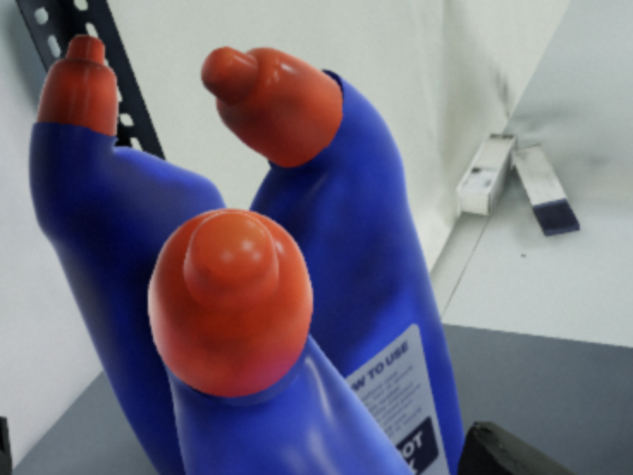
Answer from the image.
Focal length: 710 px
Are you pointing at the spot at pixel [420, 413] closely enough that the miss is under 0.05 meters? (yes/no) no
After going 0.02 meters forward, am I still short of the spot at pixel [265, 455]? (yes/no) yes
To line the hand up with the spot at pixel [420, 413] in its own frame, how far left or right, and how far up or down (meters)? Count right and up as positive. 0.069, -0.105
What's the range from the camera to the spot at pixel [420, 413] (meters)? 0.258
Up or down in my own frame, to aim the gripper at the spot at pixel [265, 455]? down
